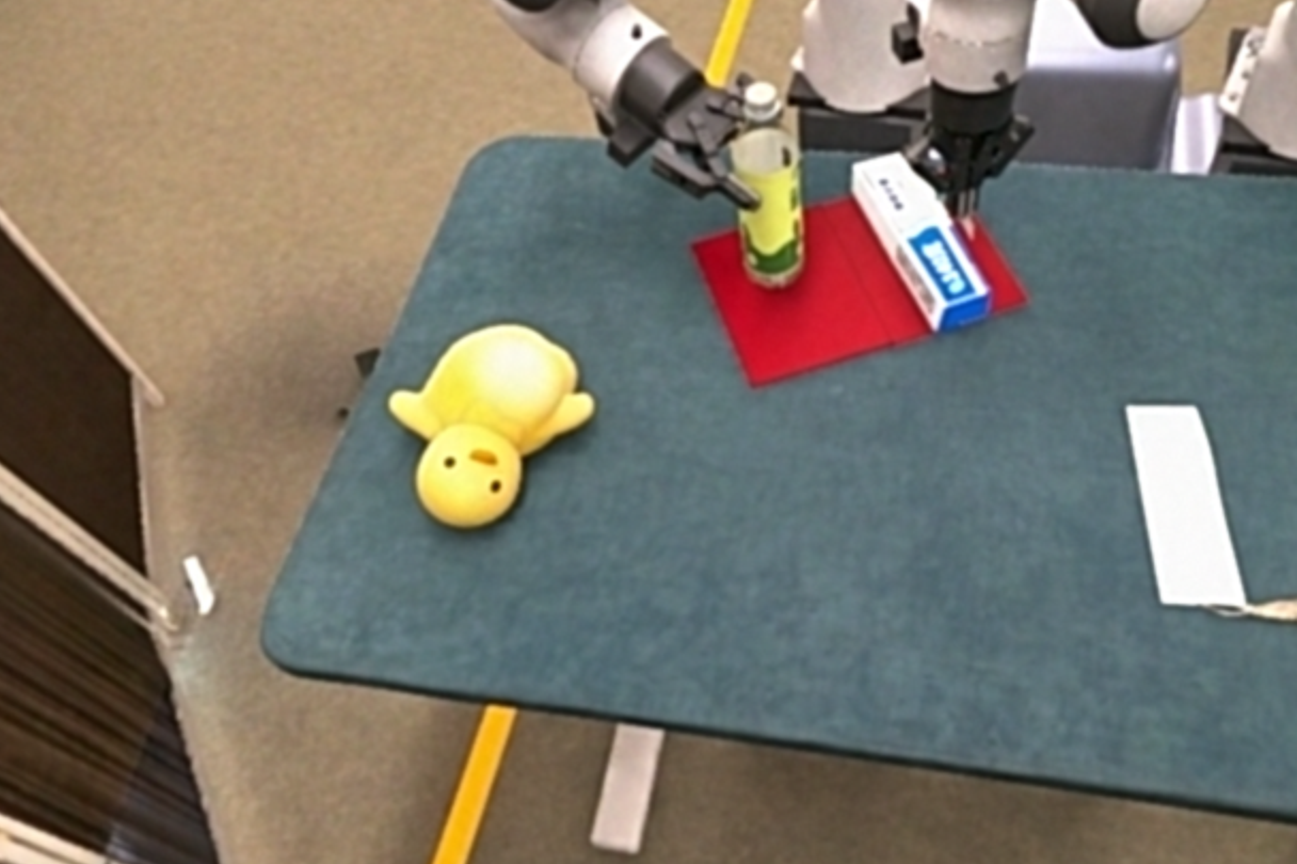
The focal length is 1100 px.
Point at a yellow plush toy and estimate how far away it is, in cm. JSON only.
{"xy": [466, 464], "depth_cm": 99.7}
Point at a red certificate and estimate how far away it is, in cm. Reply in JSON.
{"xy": [856, 276], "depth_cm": 117.5}
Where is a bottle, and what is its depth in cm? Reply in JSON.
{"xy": [775, 248], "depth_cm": 107.5}
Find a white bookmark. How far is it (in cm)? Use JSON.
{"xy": [1195, 515], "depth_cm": 98.9}
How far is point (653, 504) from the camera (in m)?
1.050
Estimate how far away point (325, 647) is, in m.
1.001
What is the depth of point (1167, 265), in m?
1.149
